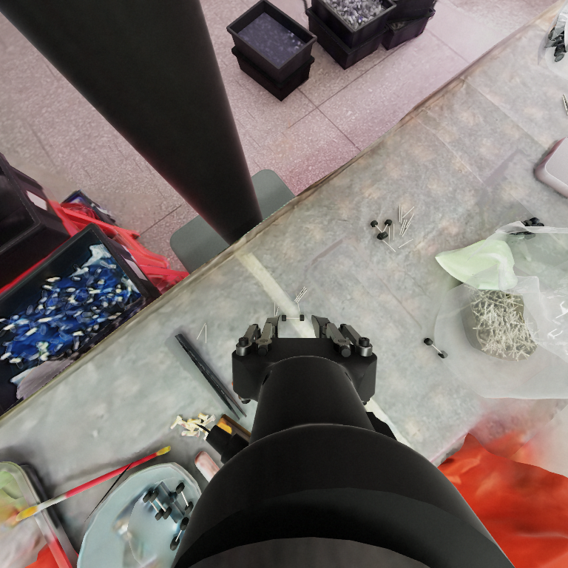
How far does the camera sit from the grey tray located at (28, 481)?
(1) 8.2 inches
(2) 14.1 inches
(1) 8.2 inches
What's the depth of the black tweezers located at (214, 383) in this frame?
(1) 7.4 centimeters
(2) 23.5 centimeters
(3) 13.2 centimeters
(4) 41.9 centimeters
(2) 23.5 centimeters
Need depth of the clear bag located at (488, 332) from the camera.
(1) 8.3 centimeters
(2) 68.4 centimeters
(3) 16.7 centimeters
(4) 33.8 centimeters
(3) 16.7 centimeters
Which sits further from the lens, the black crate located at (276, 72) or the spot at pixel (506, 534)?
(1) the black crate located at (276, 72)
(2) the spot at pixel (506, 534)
(1) the black crate located at (276, 72)
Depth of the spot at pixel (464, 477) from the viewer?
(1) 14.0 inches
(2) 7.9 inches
(2) 7.9 inches
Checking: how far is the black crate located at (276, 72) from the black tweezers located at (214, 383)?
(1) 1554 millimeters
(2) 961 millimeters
(1) 1554 millimeters
